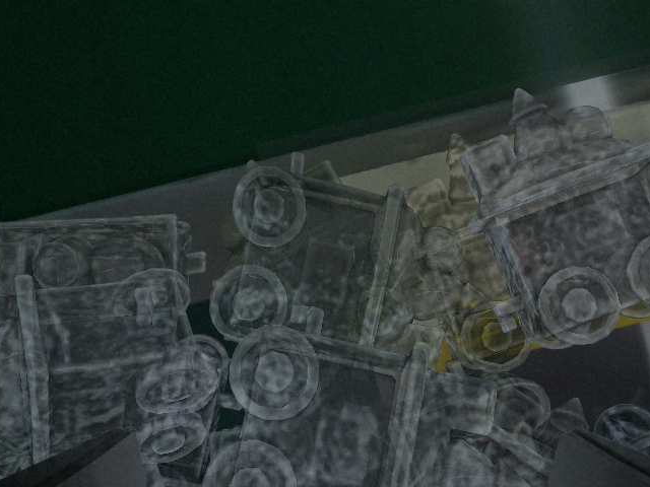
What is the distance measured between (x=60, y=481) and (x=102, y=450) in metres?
0.014

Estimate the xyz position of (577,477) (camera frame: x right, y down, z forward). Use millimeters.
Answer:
(29, 27, 97)

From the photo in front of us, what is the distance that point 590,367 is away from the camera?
0.934ft

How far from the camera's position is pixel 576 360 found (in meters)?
0.285

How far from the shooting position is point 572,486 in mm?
99

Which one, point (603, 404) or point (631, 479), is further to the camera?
point (603, 404)

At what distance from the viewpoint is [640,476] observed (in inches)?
3.11

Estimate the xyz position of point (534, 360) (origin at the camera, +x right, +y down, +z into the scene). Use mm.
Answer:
(72, 40, 285)

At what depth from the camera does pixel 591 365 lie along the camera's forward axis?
0.934 ft

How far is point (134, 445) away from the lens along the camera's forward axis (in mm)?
104

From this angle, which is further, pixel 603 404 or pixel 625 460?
pixel 603 404

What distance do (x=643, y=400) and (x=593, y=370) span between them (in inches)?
0.77

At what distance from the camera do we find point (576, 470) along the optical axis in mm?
97

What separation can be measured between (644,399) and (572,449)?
0.204 m

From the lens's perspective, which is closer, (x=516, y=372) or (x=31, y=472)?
(x=31, y=472)

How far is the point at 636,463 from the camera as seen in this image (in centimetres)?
8.3

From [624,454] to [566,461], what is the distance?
1.5 centimetres
